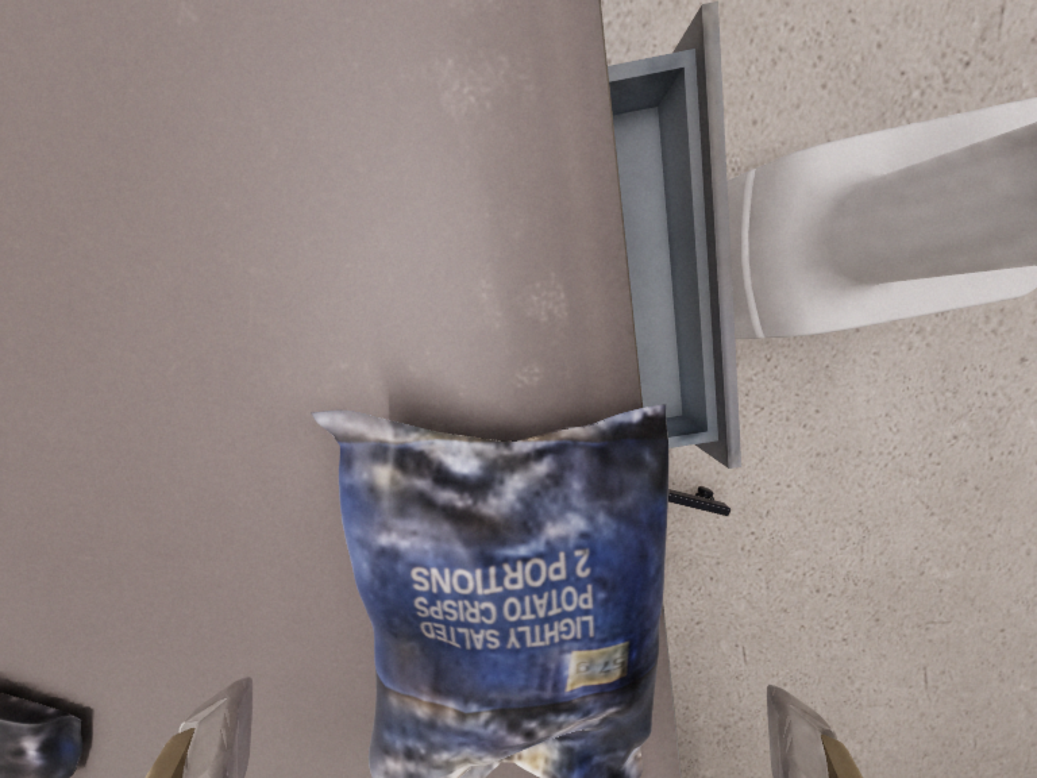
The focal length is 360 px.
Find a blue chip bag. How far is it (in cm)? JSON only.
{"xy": [489, 551], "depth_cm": 12.2}
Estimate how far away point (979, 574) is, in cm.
116.2
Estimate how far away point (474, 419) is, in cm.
16.1
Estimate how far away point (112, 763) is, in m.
0.20
